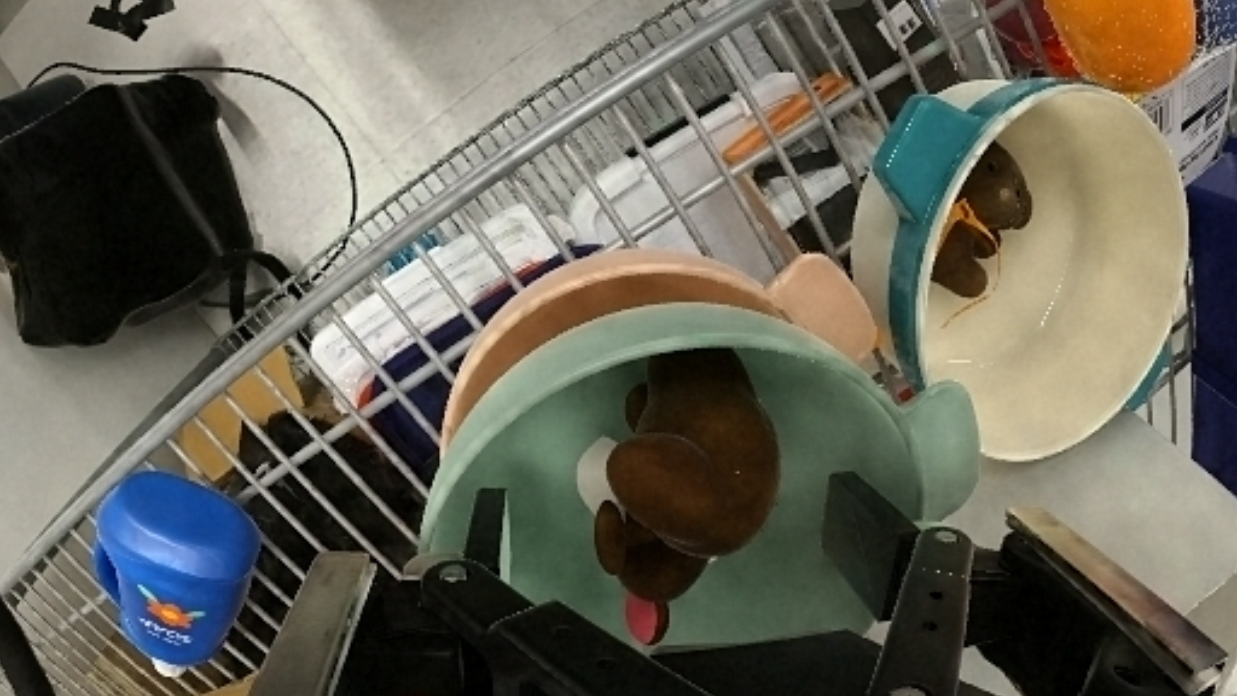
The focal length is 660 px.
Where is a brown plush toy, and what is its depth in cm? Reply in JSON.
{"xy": [730, 477], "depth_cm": 12.5}
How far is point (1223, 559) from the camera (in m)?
0.116
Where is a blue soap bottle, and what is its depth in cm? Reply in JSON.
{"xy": [179, 576], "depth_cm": 22.3}
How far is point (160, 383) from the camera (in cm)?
84.6
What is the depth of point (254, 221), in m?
0.943
